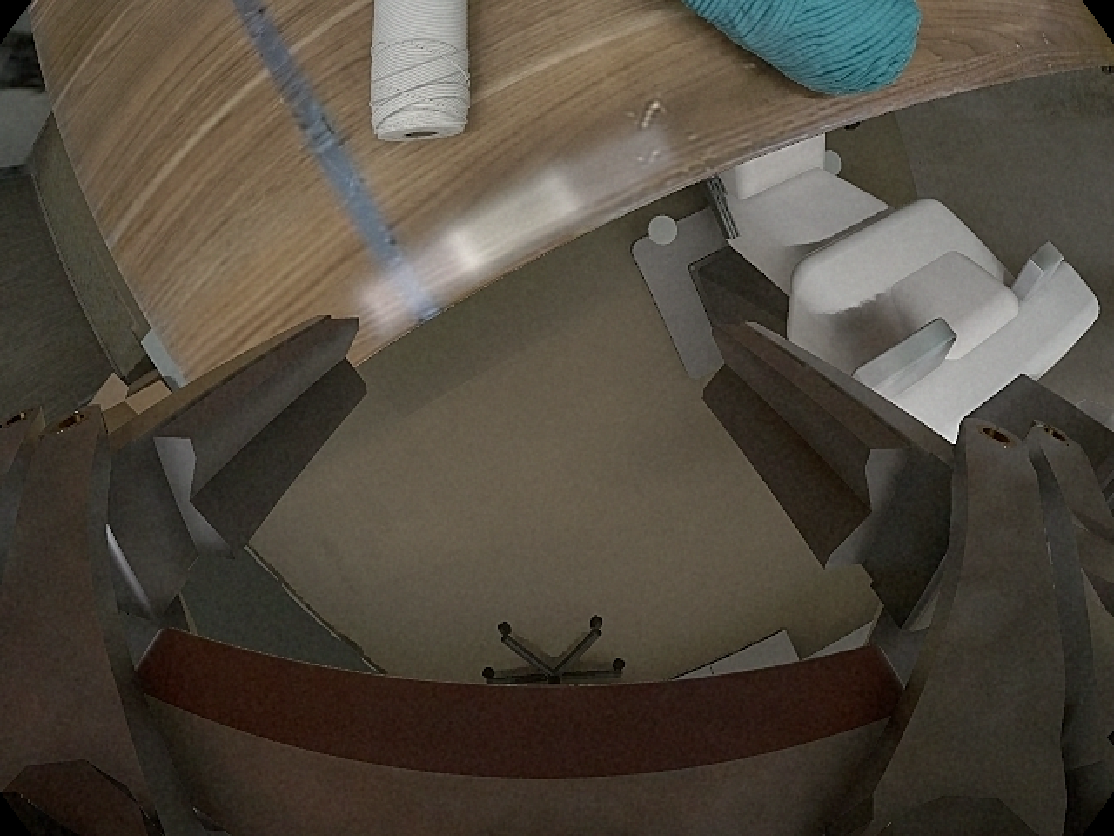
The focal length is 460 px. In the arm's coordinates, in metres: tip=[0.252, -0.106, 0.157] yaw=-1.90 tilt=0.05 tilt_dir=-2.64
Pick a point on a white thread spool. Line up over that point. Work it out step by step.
White thread spool: pixel (430, 51)
Spot straight below the gripper: (529, 253)
Error right in the picture ≈ -0.054 m
Error up in the picture ≈ 0.119 m
Picture right, in the arm's axes = (cos(yaw), sin(yaw)) = (cos(-1.90), sin(-1.90)) = (-0.323, -0.946)
Picture up, in the arm's axes = (-sin(yaw), cos(yaw)) = (0.946, -0.323)
Move = error right * picture right + error up * picture up = -0.054 * (-0.323, -0.946) + 0.119 * (0.946, -0.323) = (0.130, 0.013) m
Target = tip + move = (0.252, -0.106) + (0.130, 0.013) = (0.382, -0.093) m
Length of the move = sqrt(0.130^2 + 0.013^2) = 0.131 m
Lined up before the move (within 0.02 m)? 0.131 >= 0.02, so no
